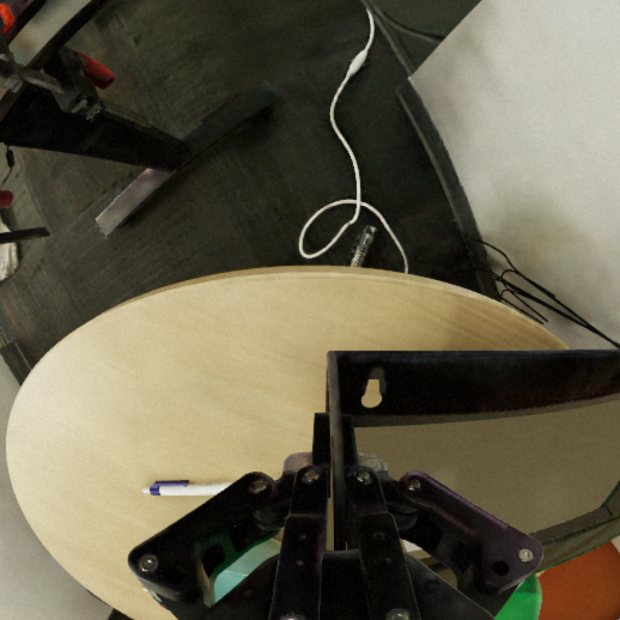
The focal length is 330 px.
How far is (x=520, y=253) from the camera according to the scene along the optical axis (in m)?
0.651

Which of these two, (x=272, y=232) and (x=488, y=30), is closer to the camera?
(x=488, y=30)

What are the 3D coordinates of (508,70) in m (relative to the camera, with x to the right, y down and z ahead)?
(0.319, -0.398, 0.369)

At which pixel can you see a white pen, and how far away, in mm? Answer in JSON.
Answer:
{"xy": [155, 490], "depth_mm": 245}

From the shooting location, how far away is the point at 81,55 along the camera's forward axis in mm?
208

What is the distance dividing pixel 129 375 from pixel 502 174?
28.50 inches

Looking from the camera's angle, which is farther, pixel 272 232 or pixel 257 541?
pixel 272 232

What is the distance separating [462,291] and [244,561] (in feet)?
0.895

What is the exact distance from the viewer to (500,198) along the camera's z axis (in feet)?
2.042

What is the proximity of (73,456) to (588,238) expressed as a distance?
0.762 metres

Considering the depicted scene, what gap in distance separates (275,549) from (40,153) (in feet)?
4.319

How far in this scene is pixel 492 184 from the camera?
2.062ft

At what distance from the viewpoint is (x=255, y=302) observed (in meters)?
0.204

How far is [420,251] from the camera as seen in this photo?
93.1 cm

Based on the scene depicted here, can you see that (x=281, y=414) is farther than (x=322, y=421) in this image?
Yes

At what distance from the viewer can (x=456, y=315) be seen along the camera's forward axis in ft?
0.685

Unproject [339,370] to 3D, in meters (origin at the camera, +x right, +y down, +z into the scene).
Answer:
(0.014, 0.029, 0.155)

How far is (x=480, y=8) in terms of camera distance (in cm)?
31.9
